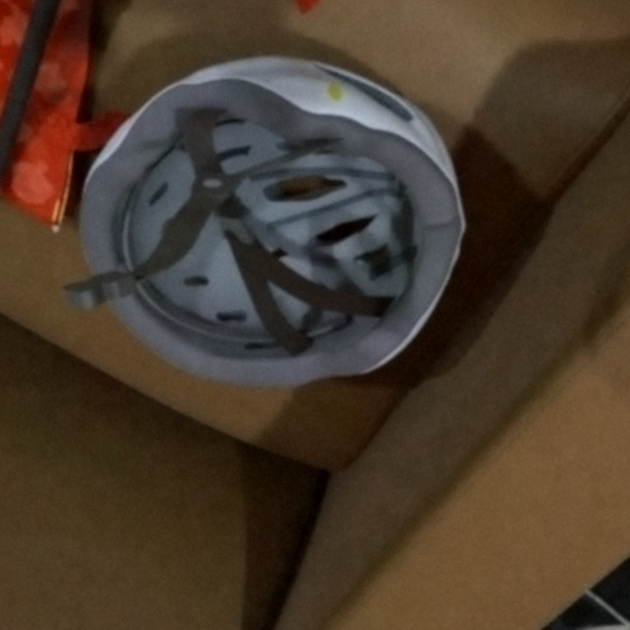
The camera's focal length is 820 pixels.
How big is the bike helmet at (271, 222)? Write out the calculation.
Real span: about 21.7 cm
Endpoints: (109, 141), (435, 304)
Apparent span = sqrt((435 - 109)^2 + (304 - 141)^2) = 364 px
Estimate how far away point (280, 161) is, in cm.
41.8
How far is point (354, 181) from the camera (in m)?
0.56
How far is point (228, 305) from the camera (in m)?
0.60
